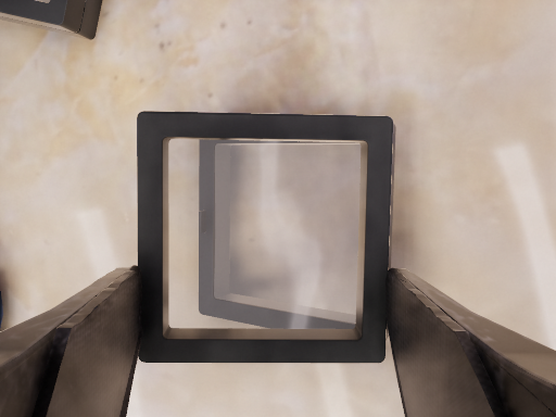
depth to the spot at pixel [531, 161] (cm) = 18
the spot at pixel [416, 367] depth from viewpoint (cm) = 12
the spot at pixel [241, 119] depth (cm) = 14
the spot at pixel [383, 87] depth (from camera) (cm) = 19
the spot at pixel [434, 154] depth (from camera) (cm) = 19
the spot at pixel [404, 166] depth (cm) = 19
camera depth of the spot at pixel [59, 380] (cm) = 9
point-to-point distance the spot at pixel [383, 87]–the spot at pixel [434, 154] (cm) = 3
